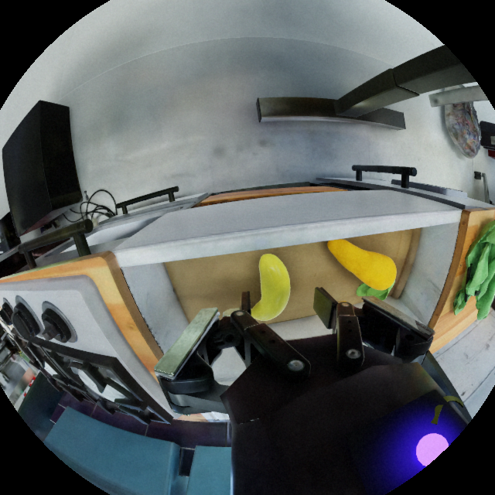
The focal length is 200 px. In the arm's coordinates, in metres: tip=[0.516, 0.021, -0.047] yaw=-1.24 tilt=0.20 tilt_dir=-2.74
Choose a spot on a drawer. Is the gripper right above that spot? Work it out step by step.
Drawer: at (174, 203)
Where the gripper would land: (280, 290)
Gap right in the picture ≈ -0.203 m
Gap up in the picture ≈ 0.042 m
Picture right, in the arm's axes = (cos(yaw), sin(yaw)) = (cos(-1.24), sin(-1.24)) = (0.325, -0.946)
Picture up, in the arm's axes = (-sin(yaw), cos(yaw)) = (0.946, 0.325)
Move = gap right · picture right + gap up · picture up = -0.203 · (0.325, -0.946) + 0.042 · (0.946, 0.325) = (-0.026, 0.206) m
New position = tip + move = (0.516, 0.021) + (-0.026, 0.206) = (0.490, 0.227) m
Distance to move = √((-0.026)² + 0.206²) = 0.208 m
Lined up (within 0.02 m)? 0.208 ≥ 0.02, so no
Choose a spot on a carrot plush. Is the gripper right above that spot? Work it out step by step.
Carrot plush: at (368, 265)
Where the gripper would land: (280, 290)
Gap right in the picture ≈ 0.099 m
Gap up in the picture ≈ 0.016 m
Picture right, in the arm's axes = (cos(yaw), sin(yaw)) = (cos(-1.24), sin(-1.24)) = (0.325, -0.946)
Picture up, in the arm's axes = (-sin(yaw), cos(yaw)) = (0.946, 0.325)
Move = gap right · picture right + gap up · picture up = 0.099 · (0.325, -0.946) + 0.016 · (0.946, 0.325) = (0.047, -0.088) m
New position = tip + move = (0.516, 0.021) + (0.047, -0.088) = (0.563, -0.067) m
Distance to move = √(0.047² + (-0.088)²) = 0.100 m
Lined up (within 0.02 m)? 0.100 ≥ 0.02, so no
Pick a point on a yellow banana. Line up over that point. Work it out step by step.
Yellow banana: at (271, 307)
Where the gripper would land: (280, 290)
Gap right in the picture ≈ -0.007 m
Gap up in the picture ≈ -0.022 m
Picture right, in the arm's axes = (cos(yaw), sin(yaw)) = (cos(-1.24), sin(-1.24)) = (0.325, -0.946)
Picture up, in the arm's axes = (-sin(yaw), cos(yaw)) = (0.946, 0.325)
Move = gap right · picture right + gap up · picture up = -0.007 · (0.325, -0.946) + (-0.022) · (0.946, 0.325) = (-0.023, -0.001) m
New position = tip + move = (0.516, 0.021) + (-0.023, -0.001) = (0.493, 0.020) m
Distance to move = √((-0.023)² + (-0.001)²) = 0.023 m
Lined up before moving (within 0.02 m)? 0.023 ≥ 0.02, so no
